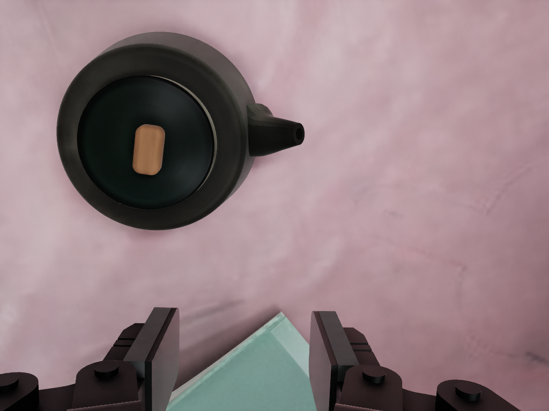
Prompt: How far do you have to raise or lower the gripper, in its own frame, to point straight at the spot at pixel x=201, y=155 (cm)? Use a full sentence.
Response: The gripper's vertical error to the spot at pixel x=201, y=155, expressed in its own frame, is 5.0 cm up.

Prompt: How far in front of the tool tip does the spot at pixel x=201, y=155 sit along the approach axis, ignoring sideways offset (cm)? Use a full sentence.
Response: Projected onto the approach axis, the distance from the fingertips to the spot at pixel x=201, y=155 comes to 8.9 cm.

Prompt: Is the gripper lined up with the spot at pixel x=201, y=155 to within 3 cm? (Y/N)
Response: N

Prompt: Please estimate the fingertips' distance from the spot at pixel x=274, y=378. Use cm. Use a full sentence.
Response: The distance from the fingertips to the spot at pixel x=274, y=378 is 19.2 cm.

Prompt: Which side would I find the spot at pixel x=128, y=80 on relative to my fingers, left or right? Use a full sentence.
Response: Relative to the end effector, the spot at pixel x=128, y=80 falls on the left.

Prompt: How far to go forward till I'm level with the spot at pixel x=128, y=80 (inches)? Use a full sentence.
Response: Measured along the approach axis, the fingertips are short of the spot at pixel x=128, y=80 by 3.4 in.

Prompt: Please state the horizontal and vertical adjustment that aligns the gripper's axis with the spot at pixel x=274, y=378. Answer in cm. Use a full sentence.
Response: To center the spot at pixel x=274, y=378 on the tool axis, the gripper moves 1.4 cm right and 9.9 cm down.

